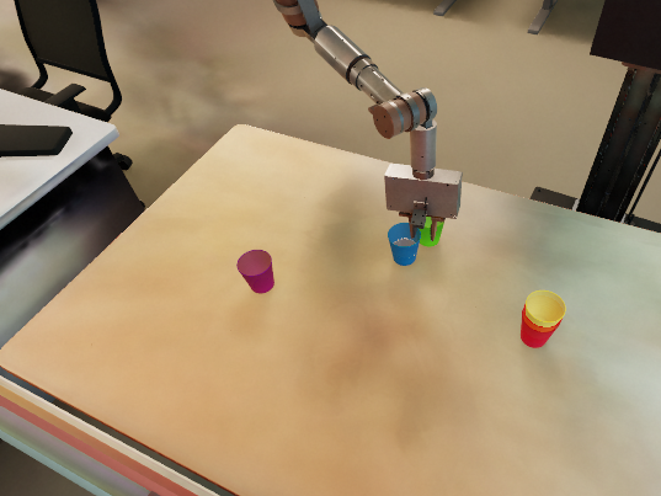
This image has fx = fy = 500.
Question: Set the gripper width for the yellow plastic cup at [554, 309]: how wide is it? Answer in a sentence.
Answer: The width of the yellow plastic cup at [554, 309] is 7.9 centimeters.

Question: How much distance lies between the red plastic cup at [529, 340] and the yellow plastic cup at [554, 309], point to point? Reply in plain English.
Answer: Straight-line distance, the red plastic cup at [529, 340] to the yellow plastic cup at [554, 309]: 7.8 centimeters.

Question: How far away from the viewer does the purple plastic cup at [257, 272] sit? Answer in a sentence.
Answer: The purple plastic cup at [257, 272] is at a depth of 115.6 centimeters.

